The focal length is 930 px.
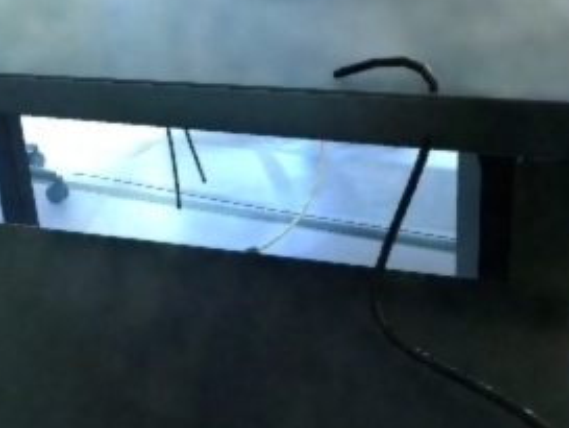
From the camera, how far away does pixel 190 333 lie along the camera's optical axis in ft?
1.050

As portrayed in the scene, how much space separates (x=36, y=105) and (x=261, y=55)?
3.65 inches

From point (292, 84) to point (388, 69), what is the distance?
0.034 metres

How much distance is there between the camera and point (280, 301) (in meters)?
0.338

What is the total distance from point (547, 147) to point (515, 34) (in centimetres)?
8.7

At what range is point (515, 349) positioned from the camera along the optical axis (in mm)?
304

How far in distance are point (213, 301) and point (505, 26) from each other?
0.509ft

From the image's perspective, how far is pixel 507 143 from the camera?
295mm

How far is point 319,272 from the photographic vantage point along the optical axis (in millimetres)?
358

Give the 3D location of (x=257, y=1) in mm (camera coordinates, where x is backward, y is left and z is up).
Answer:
(-468, 14, 106)

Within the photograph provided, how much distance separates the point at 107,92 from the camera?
35.1 centimetres

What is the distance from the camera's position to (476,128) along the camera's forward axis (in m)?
0.297

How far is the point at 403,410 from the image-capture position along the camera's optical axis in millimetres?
276

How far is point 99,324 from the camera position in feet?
1.076

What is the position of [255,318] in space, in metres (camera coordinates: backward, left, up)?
(-0.328, 0.010, -0.037)

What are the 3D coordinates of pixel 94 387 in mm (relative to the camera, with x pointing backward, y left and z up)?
(-291, 60, -55)
